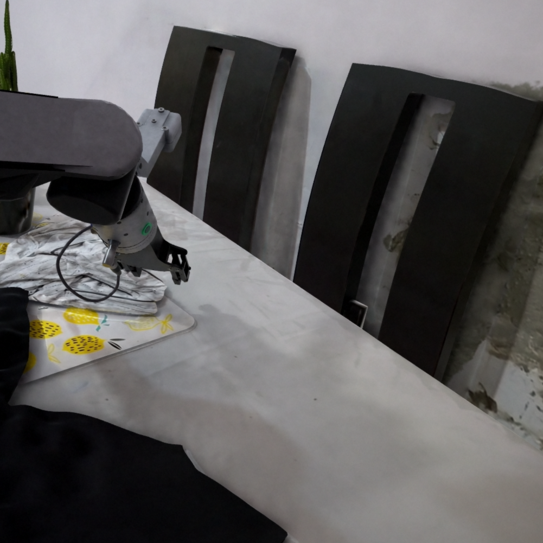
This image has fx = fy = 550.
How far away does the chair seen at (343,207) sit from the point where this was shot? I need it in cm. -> ~89.6 centimetres.
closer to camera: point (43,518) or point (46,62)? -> Point (43,518).
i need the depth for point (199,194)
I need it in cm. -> ~130.0 centimetres.
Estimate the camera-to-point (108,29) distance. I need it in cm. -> ~142.7 centimetres.
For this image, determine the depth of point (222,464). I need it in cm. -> ~48.2 centimetres.
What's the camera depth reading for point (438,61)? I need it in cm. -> ~82.8 centimetres.
